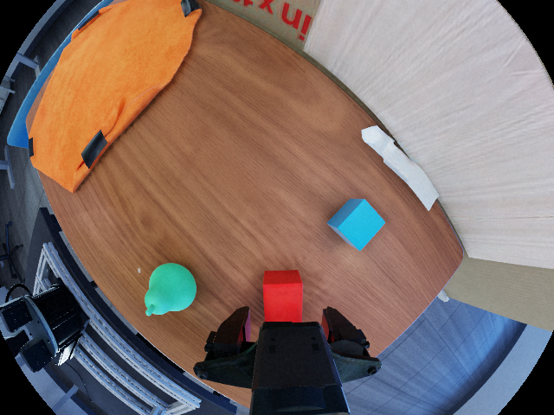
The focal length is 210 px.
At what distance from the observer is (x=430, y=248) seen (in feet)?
0.576

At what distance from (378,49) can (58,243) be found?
501mm

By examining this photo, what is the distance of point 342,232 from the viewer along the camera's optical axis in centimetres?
14.2

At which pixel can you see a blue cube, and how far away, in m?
[364,221], 0.142 m

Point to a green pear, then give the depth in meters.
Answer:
[167,288], 0.132 meters

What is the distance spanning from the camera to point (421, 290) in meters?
0.178

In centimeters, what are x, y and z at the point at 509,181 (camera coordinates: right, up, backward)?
(17.1, 1.9, -8.3)

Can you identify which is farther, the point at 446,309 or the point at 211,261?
the point at 446,309

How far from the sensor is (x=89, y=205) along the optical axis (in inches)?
6.49

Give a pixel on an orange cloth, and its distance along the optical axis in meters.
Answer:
(86, 72), 0.152 meters

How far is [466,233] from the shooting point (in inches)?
6.33

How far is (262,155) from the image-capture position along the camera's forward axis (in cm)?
16.7

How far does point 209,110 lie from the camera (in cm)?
16.4

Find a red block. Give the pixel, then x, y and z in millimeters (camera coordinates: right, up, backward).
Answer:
(286, 282), at (7, -55, -145)

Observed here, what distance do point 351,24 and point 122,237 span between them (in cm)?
27.1

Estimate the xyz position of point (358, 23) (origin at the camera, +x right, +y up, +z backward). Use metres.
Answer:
(0.057, 0.128, -0.097)

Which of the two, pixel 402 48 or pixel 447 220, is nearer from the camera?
pixel 402 48

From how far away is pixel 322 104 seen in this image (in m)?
0.166

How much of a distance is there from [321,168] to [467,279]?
28.7 centimetres

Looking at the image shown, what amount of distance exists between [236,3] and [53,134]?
0.293 metres

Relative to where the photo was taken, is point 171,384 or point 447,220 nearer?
point 447,220
